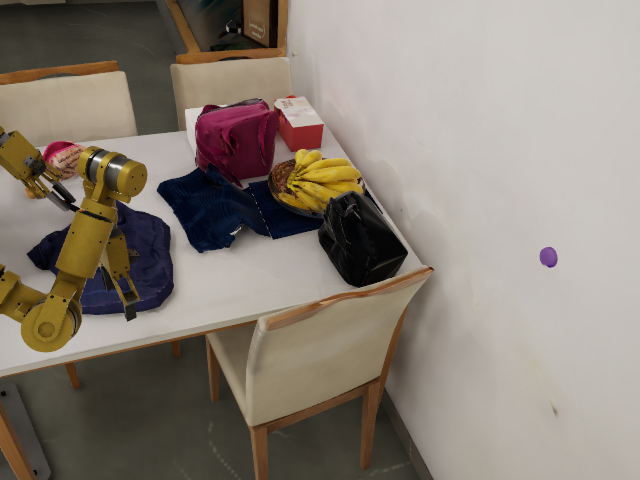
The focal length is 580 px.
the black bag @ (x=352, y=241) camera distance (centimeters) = 149
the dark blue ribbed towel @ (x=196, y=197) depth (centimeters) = 172
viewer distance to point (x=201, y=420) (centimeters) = 211
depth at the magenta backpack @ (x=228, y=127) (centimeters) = 173
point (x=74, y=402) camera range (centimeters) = 212
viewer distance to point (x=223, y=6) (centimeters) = 294
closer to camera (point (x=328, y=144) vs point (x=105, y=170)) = point (x=105, y=170)
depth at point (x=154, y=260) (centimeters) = 152
